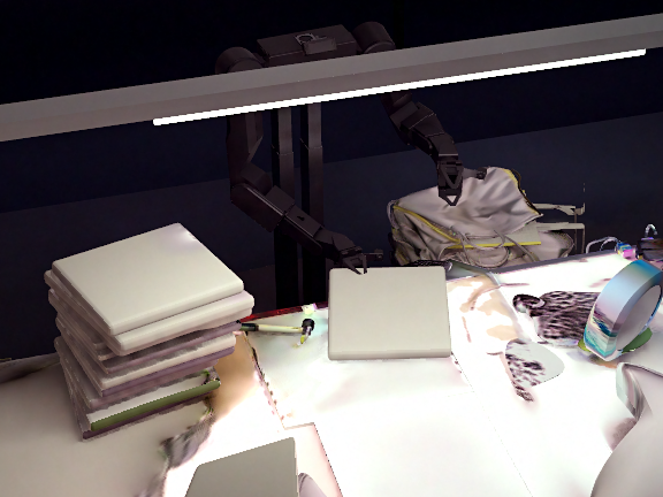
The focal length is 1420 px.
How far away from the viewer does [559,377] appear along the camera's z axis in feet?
12.036

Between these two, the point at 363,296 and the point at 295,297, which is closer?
the point at 363,296

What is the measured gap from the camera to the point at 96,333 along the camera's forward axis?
11.514 ft

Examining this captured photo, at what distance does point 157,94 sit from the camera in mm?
2894

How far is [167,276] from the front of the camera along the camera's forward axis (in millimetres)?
3552

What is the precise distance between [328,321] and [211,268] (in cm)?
42.4

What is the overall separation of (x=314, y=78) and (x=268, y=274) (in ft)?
6.469

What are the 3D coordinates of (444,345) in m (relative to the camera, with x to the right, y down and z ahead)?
(0.300, 0.257, 3.755)

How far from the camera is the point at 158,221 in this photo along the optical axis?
5.585 meters

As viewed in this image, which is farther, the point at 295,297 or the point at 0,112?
the point at 295,297

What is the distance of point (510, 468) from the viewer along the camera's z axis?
3.410 m

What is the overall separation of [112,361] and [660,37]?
1.510 metres

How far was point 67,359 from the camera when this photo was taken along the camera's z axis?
11.979 ft

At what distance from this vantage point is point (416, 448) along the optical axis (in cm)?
347.4

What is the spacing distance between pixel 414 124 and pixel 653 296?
0.959 m

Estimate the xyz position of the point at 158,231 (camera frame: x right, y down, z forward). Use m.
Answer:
(-0.455, -0.044, 3.722)

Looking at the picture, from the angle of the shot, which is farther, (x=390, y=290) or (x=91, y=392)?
(x=390, y=290)
